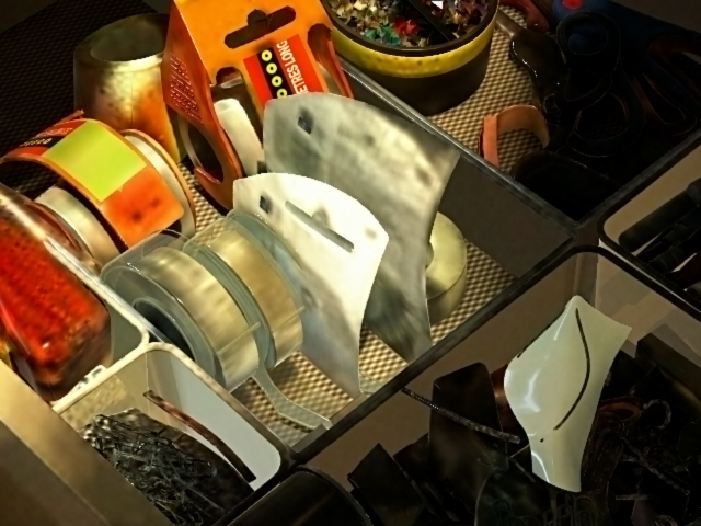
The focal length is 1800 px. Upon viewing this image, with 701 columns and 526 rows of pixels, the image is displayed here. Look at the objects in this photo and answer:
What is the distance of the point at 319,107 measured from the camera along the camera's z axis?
65.4 centimetres

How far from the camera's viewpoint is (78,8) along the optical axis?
85.1 cm

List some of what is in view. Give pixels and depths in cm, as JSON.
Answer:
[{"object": "packing tape holder", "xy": [151, 194], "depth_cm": 69.3}]

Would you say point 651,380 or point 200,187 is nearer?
point 651,380

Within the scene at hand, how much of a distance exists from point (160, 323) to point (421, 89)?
0.177 metres

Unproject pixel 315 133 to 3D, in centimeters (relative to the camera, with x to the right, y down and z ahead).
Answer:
(-1.3, -4.7, 65.9)

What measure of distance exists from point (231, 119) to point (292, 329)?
101mm

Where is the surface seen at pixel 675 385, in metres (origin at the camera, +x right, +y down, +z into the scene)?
(0.122, 0.046, 0.678)

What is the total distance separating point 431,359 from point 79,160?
0.520 ft

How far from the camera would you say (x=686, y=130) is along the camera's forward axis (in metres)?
0.781

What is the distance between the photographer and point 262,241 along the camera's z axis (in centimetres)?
69.0

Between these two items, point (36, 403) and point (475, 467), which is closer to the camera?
point (36, 403)

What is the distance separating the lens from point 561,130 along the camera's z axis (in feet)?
2.515

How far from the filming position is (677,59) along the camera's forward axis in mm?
825

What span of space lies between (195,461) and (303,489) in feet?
0.192

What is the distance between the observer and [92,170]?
69.2 cm

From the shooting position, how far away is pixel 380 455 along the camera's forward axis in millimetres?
641

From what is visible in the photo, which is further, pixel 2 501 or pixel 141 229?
pixel 141 229
